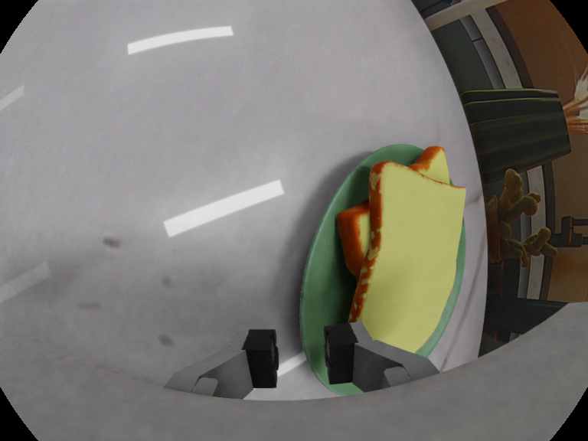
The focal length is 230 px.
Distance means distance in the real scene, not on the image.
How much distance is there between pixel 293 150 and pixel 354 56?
0.099 m

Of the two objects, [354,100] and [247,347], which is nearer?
[247,347]

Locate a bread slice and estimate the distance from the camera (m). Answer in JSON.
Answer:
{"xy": [395, 305], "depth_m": 0.110}

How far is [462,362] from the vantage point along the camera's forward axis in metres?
0.269

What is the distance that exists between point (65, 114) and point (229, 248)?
0.360 feet

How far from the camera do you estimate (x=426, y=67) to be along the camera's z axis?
0.625ft

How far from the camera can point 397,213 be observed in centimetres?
10.1

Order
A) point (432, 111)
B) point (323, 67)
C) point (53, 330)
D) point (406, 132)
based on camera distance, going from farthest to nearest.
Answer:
1. point (432, 111)
2. point (406, 132)
3. point (323, 67)
4. point (53, 330)

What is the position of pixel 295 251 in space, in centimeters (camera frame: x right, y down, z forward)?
(0.1, 1.6, 12.1)

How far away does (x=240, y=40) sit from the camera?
10.3 cm

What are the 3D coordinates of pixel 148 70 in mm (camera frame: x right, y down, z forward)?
(-72, -74, 82)

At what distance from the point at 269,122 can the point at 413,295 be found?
0.410 feet

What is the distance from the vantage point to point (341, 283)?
0.128 m

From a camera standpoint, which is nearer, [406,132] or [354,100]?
[354,100]

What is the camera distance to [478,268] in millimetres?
254

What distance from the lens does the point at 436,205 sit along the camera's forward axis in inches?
4.64

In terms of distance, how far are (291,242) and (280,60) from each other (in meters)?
0.106

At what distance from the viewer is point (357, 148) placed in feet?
0.459
